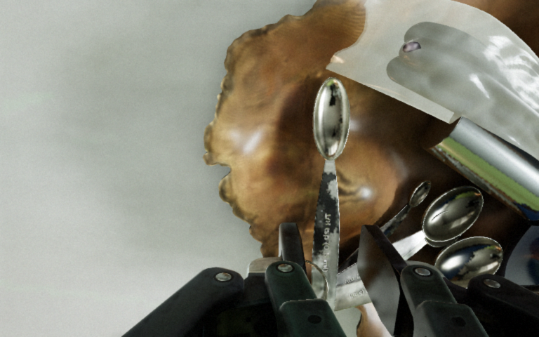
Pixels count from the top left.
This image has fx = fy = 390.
Input: What is the lateral distance, with direction, from the gripper tips to the shiny metal cylinder at pixel [495, 169] in meters? Leave out the unit. Positive means right.
Output: 0.096
Input: How far the fingers are from the measuring spoons at pixel [346, 285] in meters? Leave out the unit.
Output: 0.064
Input: Is pixel [368, 298] leftwards compared to the claw? Write 1 for yes and 0 for no.
Output: 0
Input: Along the approach vector, what's the offset from the TCP to the shiny metal cylinder at pixel [495, 169] in meters? Leave out the unit.
Output: 0.047
Input: Looking at the wrist feed, should the fingers be moved up or down to point at pixel [109, 74]?
Output: up
Input: I need the approach-axis distance from the fingertips to pixel [191, 66]. Answer in meters. Leave out the unit.
Output: 0.093
